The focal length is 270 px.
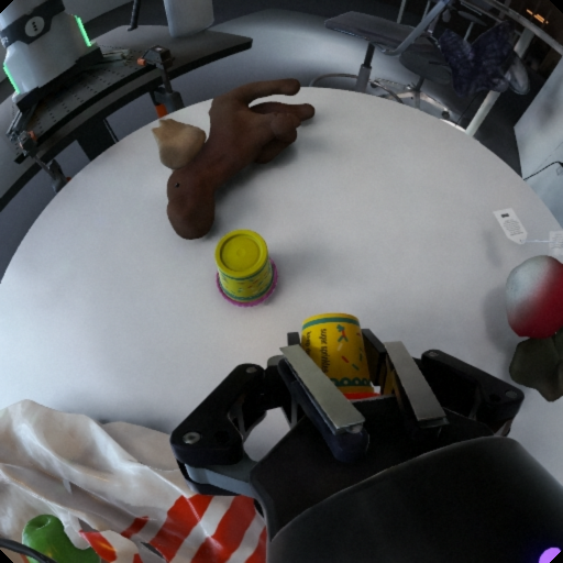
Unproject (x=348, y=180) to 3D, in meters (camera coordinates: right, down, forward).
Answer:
(0.074, -0.112, 0.279)

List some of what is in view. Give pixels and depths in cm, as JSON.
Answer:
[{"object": "plush radish", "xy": [528, 363], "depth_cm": 18.2}, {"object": "tall seat", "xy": [393, 33], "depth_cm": 73.3}, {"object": "brown toy", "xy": [238, 138], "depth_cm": 23.1}]

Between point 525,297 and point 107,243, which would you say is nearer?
point 525,297

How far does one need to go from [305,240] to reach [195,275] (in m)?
0.107

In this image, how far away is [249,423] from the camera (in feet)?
0.356

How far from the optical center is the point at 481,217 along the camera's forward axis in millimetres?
276

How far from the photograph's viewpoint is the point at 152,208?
25.8 cm

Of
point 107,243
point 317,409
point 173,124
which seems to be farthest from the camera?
point 107,243

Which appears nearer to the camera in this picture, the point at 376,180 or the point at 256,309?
the point at 256,309

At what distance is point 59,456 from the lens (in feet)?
0.373

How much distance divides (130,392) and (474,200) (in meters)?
0.452

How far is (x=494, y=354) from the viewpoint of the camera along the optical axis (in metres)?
0.215

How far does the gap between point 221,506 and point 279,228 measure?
233 millimetres

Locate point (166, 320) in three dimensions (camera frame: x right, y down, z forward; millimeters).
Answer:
(-100, 34, 218)

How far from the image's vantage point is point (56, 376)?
0.191 metres

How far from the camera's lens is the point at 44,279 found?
0.224 meters

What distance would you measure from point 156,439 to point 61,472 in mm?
87

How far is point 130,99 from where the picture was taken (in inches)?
11.27
